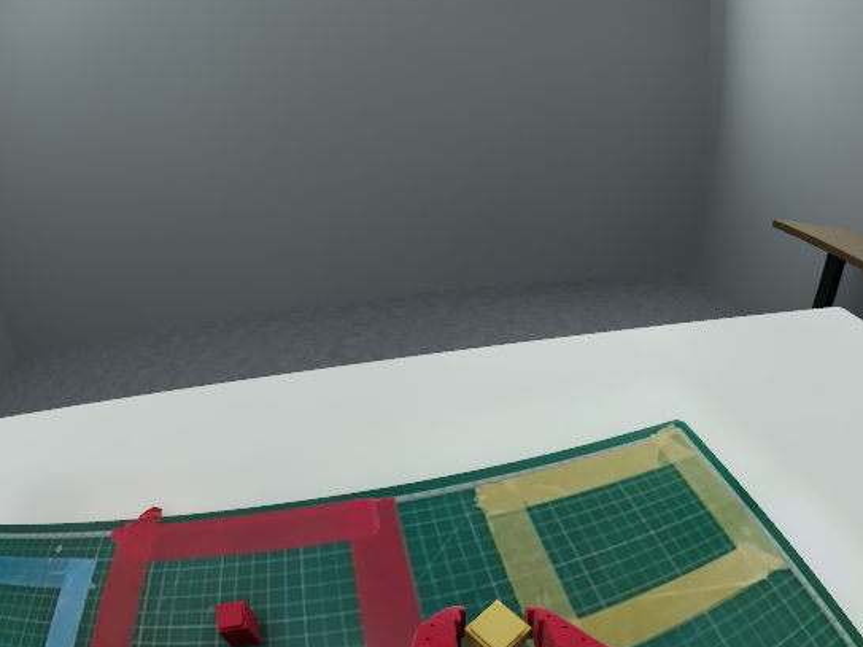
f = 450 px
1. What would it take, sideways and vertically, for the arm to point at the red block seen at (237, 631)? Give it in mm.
left: 113 mm, down: 35 mm
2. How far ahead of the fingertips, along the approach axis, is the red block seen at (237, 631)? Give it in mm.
23 mm
